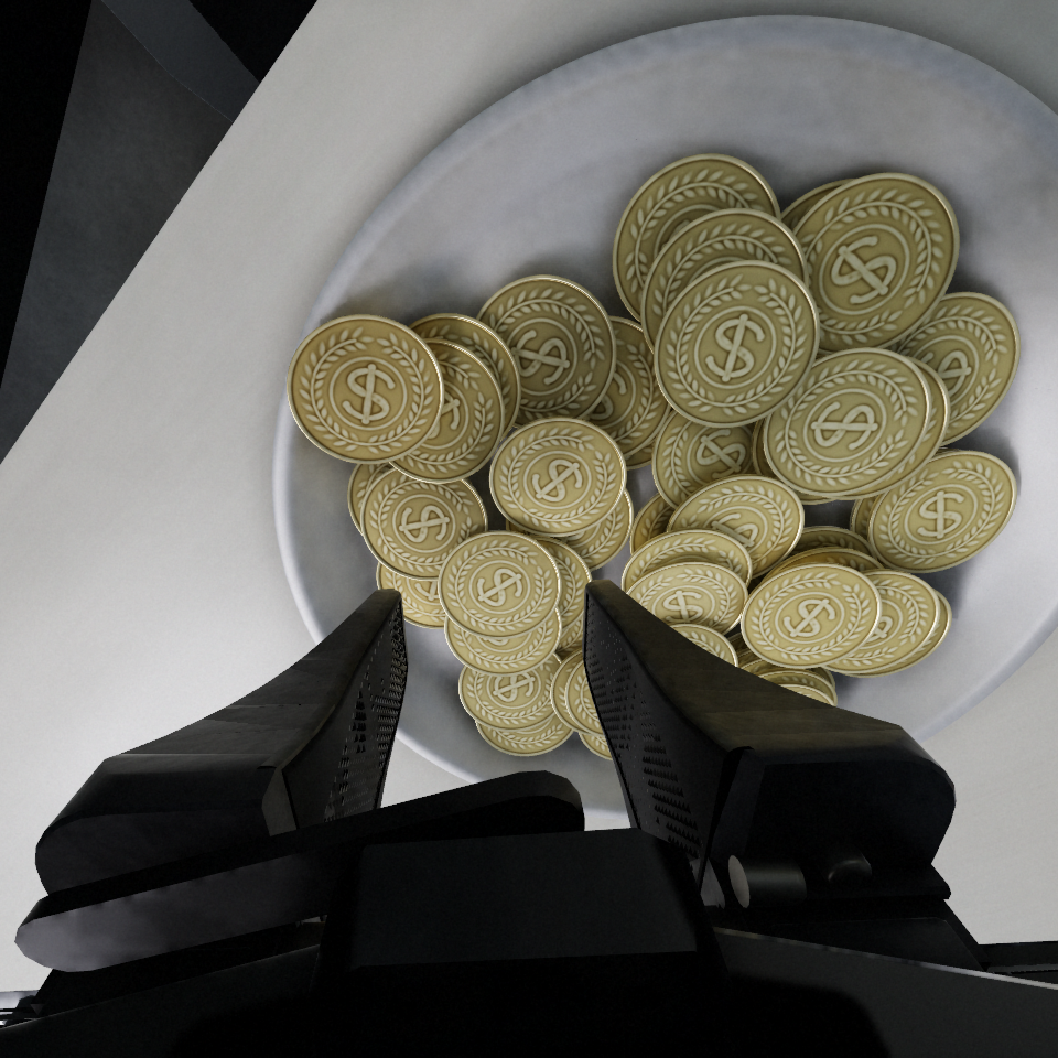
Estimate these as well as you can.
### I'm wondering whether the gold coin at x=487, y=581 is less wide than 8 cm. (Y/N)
Y

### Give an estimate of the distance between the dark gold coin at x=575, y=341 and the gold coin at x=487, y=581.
7 cm

